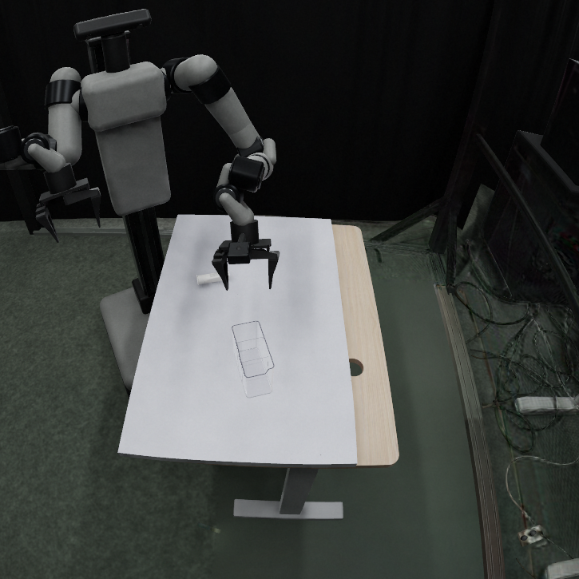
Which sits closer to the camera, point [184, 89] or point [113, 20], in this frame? Point [113, 20].
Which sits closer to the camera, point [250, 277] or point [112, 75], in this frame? Point [112, 75].
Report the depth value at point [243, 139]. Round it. About 102 centimeters.
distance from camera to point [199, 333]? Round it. About 101 centimeters.
